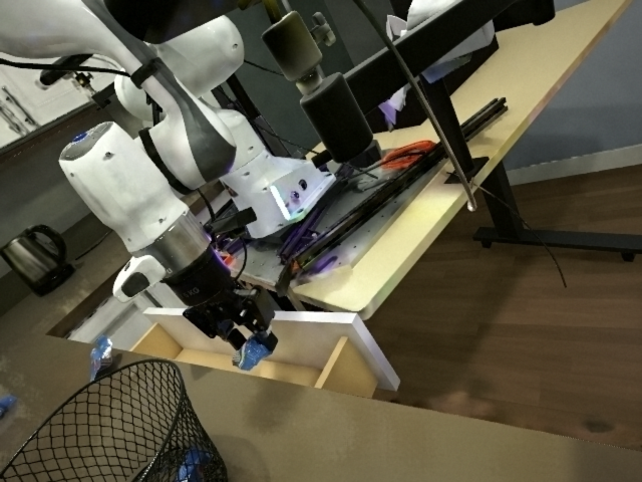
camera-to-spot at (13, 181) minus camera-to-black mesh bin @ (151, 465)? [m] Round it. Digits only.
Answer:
1.25
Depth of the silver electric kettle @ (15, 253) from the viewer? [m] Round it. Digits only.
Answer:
1.29
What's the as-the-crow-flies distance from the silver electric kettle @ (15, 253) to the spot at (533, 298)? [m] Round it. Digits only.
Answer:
1.82
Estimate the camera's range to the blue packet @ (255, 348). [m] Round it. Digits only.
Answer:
0.56
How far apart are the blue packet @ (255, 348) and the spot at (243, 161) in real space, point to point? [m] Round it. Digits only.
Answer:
0.35
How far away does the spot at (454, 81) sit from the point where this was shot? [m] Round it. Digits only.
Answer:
1.07
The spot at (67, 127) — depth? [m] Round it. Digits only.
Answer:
1.67
